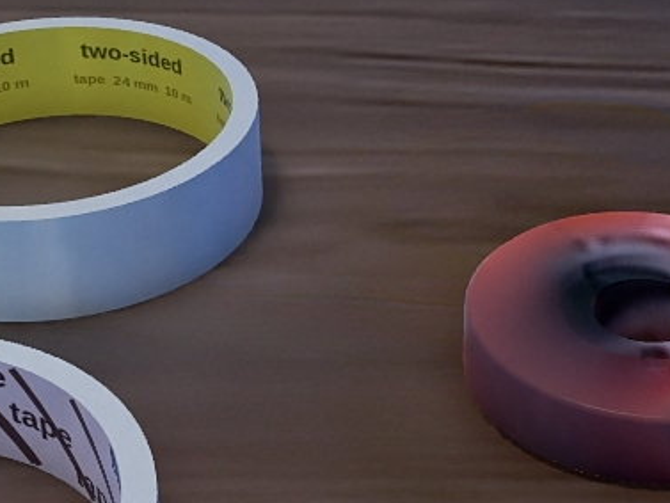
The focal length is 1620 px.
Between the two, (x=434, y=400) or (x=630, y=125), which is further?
(x=630, y=125)

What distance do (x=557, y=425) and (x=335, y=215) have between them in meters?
0.10

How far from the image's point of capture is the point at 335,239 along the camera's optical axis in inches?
13.99

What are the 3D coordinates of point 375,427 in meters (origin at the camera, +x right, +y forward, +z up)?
(0.008, 0.301, -0.032)

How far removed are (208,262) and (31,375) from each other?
0.07m

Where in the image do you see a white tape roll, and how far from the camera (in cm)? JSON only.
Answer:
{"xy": [47, 256], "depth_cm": 32.2}

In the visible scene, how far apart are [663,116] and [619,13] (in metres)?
0.06

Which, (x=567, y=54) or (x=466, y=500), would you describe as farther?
(x=567, y=54)

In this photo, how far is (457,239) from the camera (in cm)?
35.5

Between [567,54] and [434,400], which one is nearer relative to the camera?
[434,400]

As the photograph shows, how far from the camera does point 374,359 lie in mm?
318

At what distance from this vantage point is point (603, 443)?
0.28 meters

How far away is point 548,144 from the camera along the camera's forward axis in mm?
389

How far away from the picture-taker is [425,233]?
1.170 ft

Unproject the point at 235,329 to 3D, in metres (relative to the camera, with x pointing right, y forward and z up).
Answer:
(-0.020, 0.328, -0.016)

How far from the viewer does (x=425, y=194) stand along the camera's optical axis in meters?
0.37

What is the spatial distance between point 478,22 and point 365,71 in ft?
0.14

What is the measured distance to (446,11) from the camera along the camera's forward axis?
45.4 centimetres
